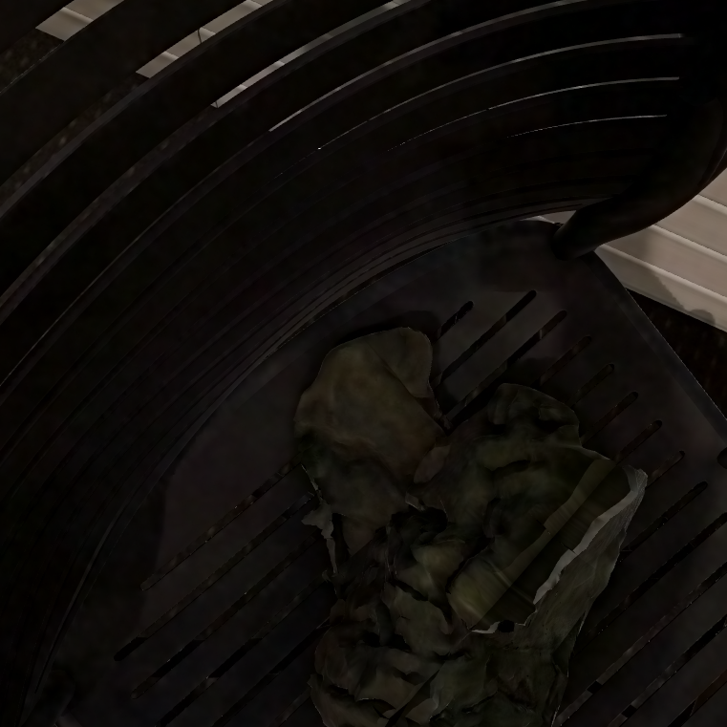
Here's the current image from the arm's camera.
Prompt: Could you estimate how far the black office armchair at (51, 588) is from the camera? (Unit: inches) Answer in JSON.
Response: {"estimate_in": 15.4}

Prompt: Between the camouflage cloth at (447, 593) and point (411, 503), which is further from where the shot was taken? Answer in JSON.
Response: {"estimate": "point (411, 503)"}

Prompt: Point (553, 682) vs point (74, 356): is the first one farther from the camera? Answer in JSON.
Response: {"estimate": true}

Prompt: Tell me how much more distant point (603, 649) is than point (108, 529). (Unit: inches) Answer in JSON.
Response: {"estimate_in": 4.2}

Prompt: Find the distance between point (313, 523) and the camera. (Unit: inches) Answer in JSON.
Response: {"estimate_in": 20.7}

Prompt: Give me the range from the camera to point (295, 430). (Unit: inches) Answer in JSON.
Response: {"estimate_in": 22.0}

